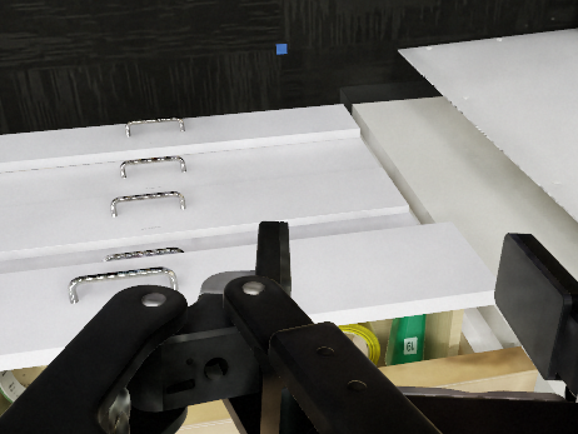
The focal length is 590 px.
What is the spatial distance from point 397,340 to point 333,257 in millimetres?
145

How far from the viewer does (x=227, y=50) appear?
4.142 feet

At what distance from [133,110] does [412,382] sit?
934 mm

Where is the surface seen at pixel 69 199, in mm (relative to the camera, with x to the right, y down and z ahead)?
(-352, -28, 948)

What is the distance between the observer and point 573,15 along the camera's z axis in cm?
134.3

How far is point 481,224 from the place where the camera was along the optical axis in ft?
2.718

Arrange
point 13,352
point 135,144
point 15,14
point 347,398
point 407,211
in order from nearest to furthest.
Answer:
point 347,398 → point 13,352 → point 407,211 → point 135,144 → point 15,14

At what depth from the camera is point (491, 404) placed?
0.092 metres

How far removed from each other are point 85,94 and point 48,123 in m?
0.108

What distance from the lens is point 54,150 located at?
3.518 ft

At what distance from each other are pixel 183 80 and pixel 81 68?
0.211m

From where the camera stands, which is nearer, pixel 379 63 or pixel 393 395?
pixel 393 395

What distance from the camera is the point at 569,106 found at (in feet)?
3.436

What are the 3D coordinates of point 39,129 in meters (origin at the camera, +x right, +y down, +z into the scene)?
(-0.545, -0.191, 1.287)

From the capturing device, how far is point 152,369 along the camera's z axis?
109 millimetres

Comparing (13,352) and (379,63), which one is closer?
(13,352)

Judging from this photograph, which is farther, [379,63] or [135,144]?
[379,63]

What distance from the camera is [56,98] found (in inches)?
49.55

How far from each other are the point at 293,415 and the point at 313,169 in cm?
91.9

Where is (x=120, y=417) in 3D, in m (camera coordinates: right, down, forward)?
(-0.025, 0.030, 0.089)

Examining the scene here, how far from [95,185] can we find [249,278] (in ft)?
3.028

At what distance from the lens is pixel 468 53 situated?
1.279 meters

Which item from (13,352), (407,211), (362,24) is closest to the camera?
(13,352)
